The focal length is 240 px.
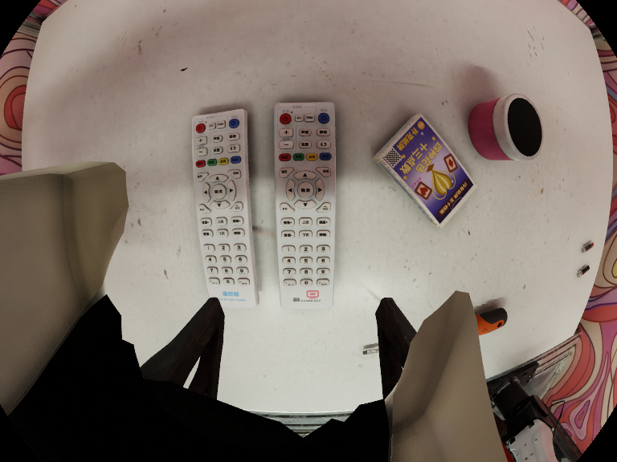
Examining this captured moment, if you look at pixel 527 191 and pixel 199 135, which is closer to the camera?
pixel 199 135

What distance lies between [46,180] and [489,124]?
0.250m

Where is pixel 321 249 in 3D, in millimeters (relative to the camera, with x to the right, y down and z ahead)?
(11, 15, 202)

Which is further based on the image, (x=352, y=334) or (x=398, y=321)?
(x=352, y=334)

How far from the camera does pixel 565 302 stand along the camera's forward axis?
257mm

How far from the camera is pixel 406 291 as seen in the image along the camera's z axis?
0.238m

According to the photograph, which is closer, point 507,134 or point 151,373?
point 151,373

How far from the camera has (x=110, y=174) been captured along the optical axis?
0.013 meters

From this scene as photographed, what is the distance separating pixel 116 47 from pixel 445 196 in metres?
0.397

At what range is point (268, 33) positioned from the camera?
17.3 centimetres

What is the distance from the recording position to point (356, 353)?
25.9cm

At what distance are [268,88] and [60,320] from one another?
0.221 meters

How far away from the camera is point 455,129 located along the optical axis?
0.640ft

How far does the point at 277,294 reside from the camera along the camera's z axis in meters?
0.238

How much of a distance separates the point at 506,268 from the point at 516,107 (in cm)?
19.6

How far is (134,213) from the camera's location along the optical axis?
0.216m

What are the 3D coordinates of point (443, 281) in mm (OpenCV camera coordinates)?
(148, 56, 236)
